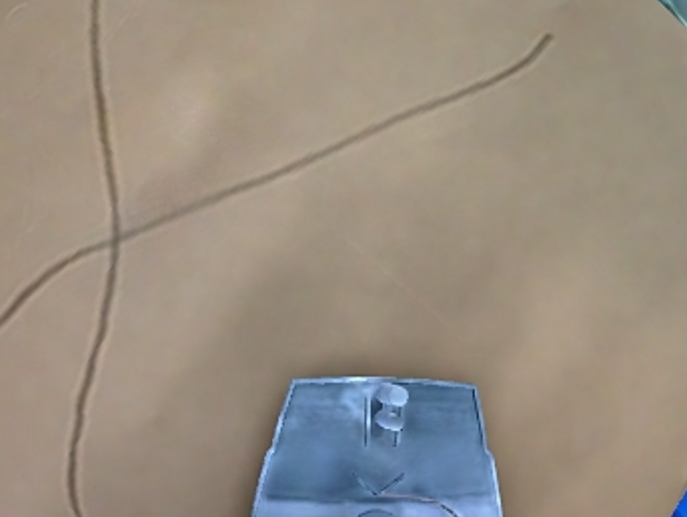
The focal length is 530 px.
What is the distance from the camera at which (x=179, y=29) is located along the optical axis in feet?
0.649

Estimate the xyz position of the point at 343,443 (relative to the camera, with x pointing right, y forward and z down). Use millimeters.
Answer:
(0, 168, 61)

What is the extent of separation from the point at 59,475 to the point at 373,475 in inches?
4.41

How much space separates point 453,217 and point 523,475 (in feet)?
0.328

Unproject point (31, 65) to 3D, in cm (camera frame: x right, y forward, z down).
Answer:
(-12.7, 18.7, -8.7)

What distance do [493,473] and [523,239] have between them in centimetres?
8.8

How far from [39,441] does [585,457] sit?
0.681ft

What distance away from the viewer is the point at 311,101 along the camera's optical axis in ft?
0.648

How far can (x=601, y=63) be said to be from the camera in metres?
0.224

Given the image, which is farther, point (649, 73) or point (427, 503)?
point (649, 73)

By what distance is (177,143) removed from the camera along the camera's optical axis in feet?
0.615

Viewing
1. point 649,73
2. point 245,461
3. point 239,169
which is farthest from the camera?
point 649,73

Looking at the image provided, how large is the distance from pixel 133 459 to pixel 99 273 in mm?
67

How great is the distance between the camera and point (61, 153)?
181mm

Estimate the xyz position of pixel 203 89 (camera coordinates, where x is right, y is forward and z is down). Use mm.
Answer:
(-52, 193, -66)

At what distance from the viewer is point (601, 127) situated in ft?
0.708

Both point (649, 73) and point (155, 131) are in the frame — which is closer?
point (155, 131)

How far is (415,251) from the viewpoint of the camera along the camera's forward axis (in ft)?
0.625

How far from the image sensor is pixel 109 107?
187 mm

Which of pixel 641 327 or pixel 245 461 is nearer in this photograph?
pixel 245 461

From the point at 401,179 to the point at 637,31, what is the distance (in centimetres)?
16.6

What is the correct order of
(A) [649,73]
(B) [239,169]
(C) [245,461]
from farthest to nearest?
(A) [649,73], (B) [239,169], (C) [245,461]

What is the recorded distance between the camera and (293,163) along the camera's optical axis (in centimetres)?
19.1
